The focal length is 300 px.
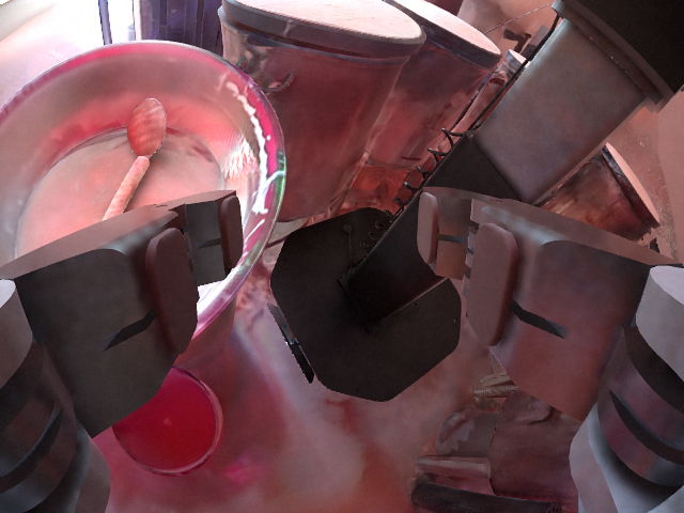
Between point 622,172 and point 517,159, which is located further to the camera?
point 622,172

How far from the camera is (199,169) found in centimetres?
42.3

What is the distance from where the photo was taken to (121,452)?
1.880 ft

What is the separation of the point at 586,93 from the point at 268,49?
1.388 ft

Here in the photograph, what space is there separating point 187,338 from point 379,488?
103.0cm

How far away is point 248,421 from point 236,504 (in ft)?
0.924

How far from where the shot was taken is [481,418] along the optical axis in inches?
32.63

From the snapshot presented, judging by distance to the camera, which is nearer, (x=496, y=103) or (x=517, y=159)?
(x=517, y=159)

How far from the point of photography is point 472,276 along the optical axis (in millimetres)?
78

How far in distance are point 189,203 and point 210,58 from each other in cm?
44.1

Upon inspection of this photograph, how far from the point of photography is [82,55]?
28.3 cm

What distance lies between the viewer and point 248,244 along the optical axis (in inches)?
12.46

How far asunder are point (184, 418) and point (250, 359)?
33.4 centimetres

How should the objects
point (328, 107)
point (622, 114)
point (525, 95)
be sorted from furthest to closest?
point (328, 107)
point (525, 95)
point (622, 114)

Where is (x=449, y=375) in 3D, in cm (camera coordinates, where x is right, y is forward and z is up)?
(41.3, 102.9, -45.8)

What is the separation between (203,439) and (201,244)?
0.643 m

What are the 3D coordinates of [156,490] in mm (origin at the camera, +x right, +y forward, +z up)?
(-548, 560, -690)

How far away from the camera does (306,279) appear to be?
76.0cm

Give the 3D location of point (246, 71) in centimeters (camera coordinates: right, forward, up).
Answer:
(-15.9, 41.1, 30.9)

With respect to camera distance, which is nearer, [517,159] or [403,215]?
[517,159]

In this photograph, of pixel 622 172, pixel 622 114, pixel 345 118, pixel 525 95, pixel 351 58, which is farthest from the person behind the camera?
pixel 622 172

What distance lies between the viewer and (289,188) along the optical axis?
659 millimetres

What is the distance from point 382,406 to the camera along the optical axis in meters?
0.902
